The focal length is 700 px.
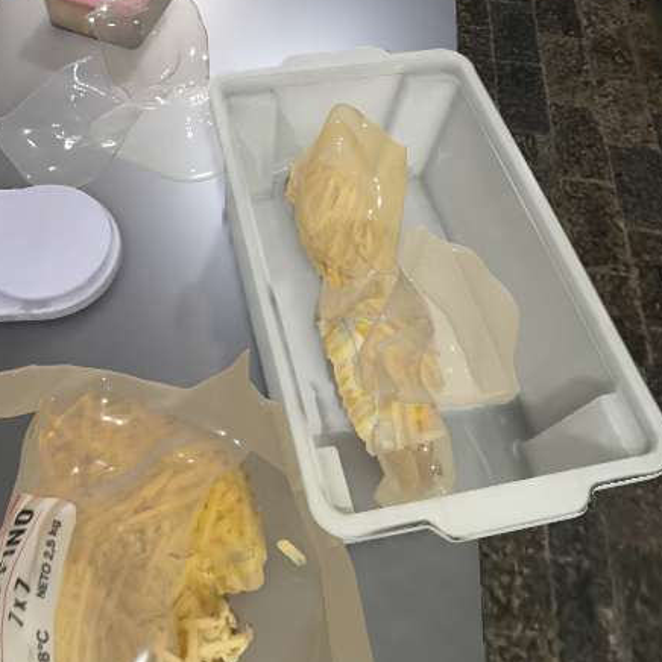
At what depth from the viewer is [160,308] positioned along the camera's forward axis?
2.315ft

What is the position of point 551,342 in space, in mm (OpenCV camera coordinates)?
(191, 6, 653)

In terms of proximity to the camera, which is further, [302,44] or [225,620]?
[302,44]

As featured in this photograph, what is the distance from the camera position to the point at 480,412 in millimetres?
710

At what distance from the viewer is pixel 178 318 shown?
27.73 inches

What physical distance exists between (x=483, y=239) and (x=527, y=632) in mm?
1020

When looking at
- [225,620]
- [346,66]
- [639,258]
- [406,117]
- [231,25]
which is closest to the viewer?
[225,620]

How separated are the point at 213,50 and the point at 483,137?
1.331 ft

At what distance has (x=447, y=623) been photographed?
0.624 meters

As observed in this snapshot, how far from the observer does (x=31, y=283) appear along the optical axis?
65.2cm

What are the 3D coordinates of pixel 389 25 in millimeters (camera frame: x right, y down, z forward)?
(82, -431, 954)

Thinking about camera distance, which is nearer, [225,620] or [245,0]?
[225,620]

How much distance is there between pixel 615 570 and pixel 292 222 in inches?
45.24

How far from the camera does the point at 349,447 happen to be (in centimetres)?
67.2

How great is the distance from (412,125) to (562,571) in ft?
3.645

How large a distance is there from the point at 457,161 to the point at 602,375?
0.270 m

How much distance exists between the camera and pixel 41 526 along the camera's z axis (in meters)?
0.467

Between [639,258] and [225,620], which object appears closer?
[225,620]

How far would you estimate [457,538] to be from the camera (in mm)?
494

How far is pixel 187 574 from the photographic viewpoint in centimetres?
53.1

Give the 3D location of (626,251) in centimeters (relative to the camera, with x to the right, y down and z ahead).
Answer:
(76.1, -22.1, 193.5)

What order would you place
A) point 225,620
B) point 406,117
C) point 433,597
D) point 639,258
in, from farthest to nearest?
point 639,258 > point 406,117 > point 433,597 > point 225,620

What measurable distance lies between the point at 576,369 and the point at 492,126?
0.234 metres
